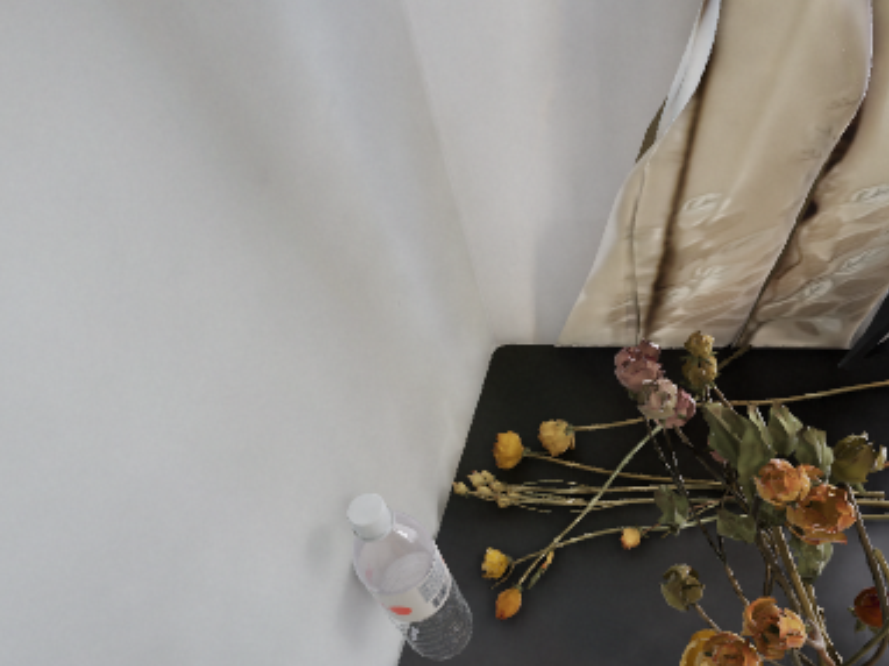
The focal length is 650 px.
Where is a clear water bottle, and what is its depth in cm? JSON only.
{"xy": [403, 576], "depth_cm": 48.3}
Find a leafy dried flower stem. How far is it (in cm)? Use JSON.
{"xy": [738, 434], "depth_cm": 23.8}
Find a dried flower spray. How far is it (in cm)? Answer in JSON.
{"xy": [636, 366], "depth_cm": 26.7}
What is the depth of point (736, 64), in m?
0.43
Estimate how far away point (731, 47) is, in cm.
42.7
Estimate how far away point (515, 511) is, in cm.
68.9
